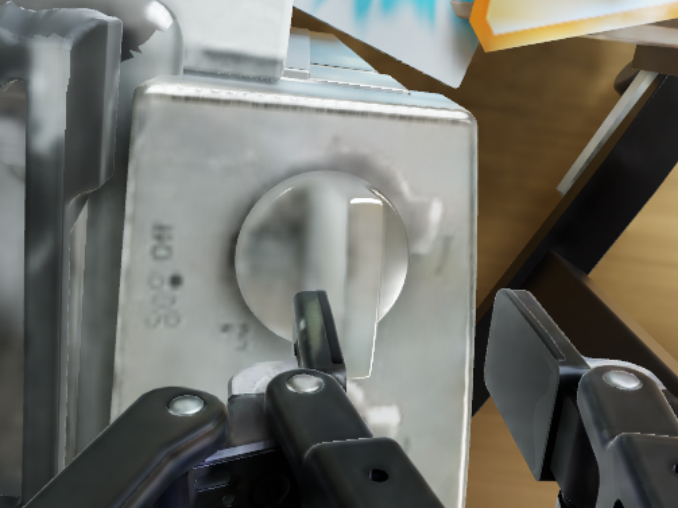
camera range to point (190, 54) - 24.7 cm
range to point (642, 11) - 73.2 cm
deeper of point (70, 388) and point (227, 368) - Point (70, 388)
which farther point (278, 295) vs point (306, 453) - Point (278, 295)
